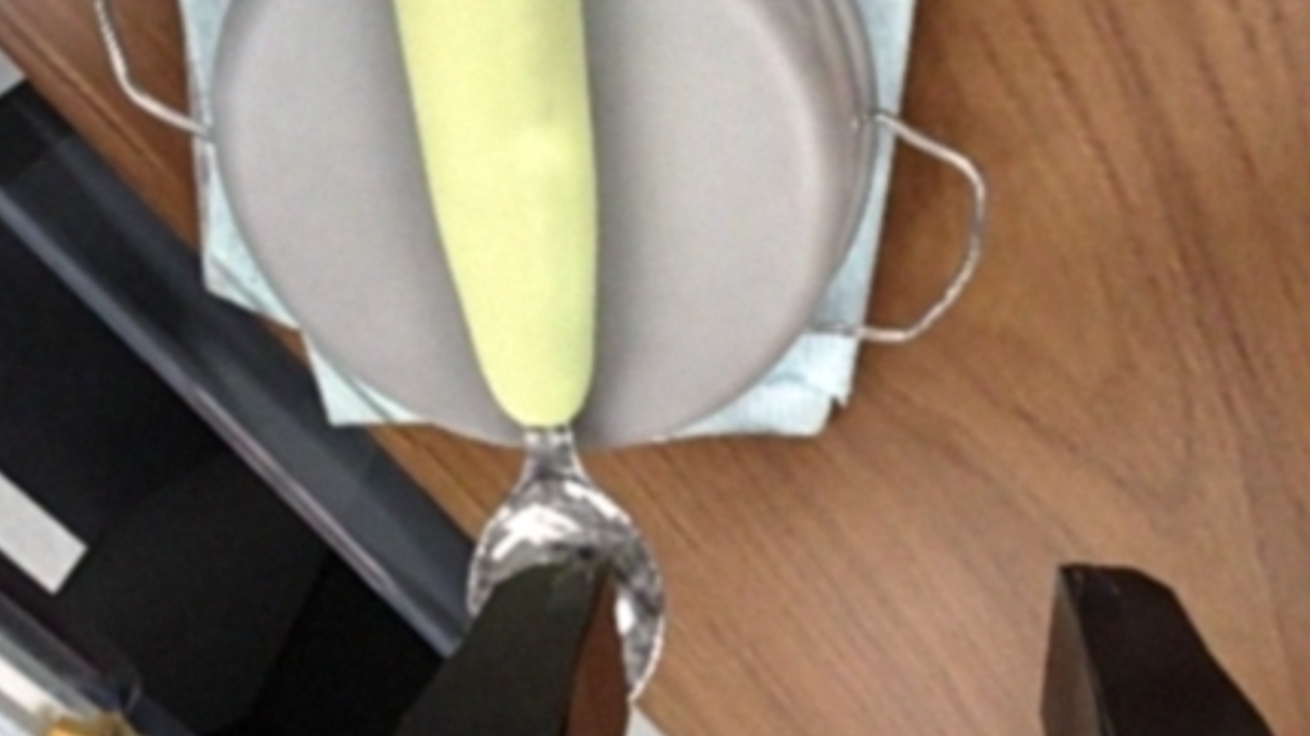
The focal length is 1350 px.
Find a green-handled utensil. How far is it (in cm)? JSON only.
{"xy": [524, 31], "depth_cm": 15.7}
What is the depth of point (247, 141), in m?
0.18
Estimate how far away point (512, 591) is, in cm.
14.4
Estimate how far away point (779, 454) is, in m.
0.26
